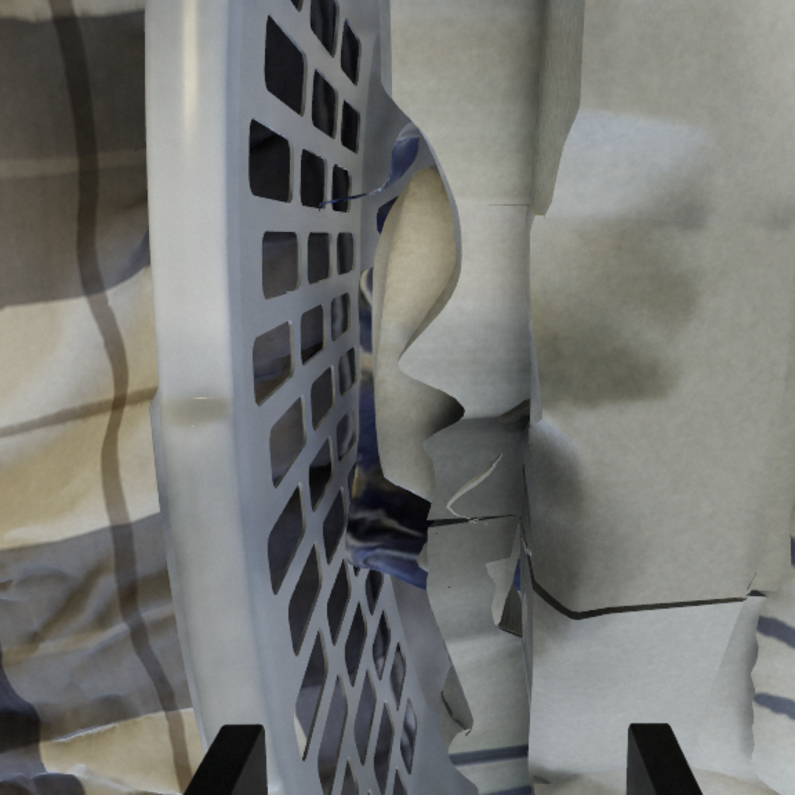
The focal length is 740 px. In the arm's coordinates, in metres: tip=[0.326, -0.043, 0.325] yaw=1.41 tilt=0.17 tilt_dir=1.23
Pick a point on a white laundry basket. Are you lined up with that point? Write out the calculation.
White laundry basket: at (195, 80)
Spot straight below the gripper: (376, 429)
Offset right in the picture ~ -0.051 m
Offset up in the picture ~ 0.135 m
Picture right, in the arm's axes = (cos(yaw), sin(yaw)) = (cos(1.41), sin(1.41)) = (0.160, 0.987)
Picture up, in the arm's axes = (-sin(yaw), cos(yaw)) = (-0.987, 0.160)
Move = offset right * picture right + offset up * picture up = -0.051 * (0.160, 0.987) + 0.135 * (-0.987, 0.160) = (-0.141, -0.029) m
Target = tip + move = (0.326, -0.043) + (-0.141, -0.029) = (0.185, -0.072) m
Distance to move = sqrt((-0.141)**2 + (-0.029)**2) = 0.144 m
Lined up (within 0.02 m)? 0.144 >= 0.02, so no
